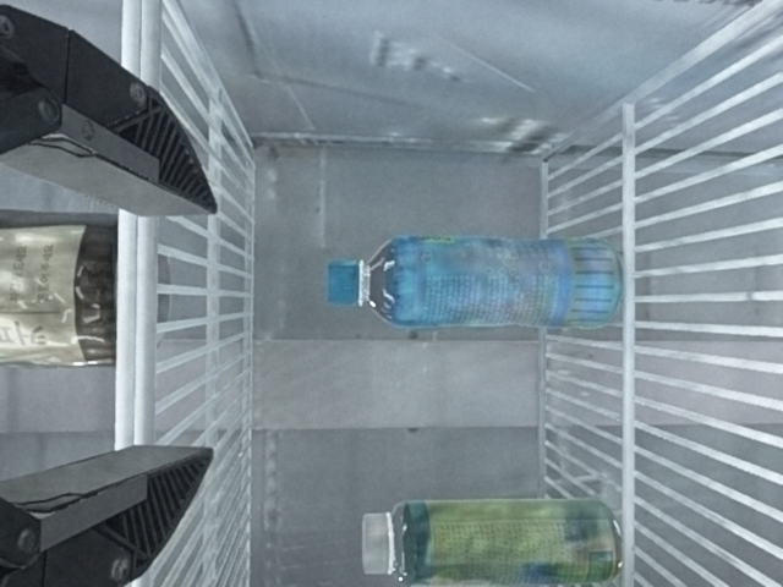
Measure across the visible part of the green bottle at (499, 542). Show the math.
Real size ≈ 15.8 cm
Edge pixels: (390, 542), (621, 542)
Apparent size = 621 − 390 = 231 px
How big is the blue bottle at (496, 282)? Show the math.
Real size ≈ 18.2 cm
Edge pixels: (356, 281), (622, 283)
Apparent size = √((622 − 356)² + (283 − 281)²) = 266 px
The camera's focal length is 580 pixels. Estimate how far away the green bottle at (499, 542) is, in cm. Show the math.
Depth = focal length × real size / apparent size = 580 × 15.8 / 231 = 39.7 cm
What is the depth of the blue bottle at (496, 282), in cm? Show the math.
Depth = focal length × real size / apparent size = 580 × 18.2 / 266 = 39.7 cm
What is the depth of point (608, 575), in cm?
40.1
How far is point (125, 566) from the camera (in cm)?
13.3
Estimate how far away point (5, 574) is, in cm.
10.0
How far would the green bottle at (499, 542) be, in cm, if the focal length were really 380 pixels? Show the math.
Depth = focal length × real size / apparent size = 380 × 15.8 / 231 = 26.0 cm
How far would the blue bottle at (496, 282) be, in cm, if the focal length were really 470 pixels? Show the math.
Depth = focal length × real size / apparent size = 470 × 18.2 / 266 = 32.2 cm
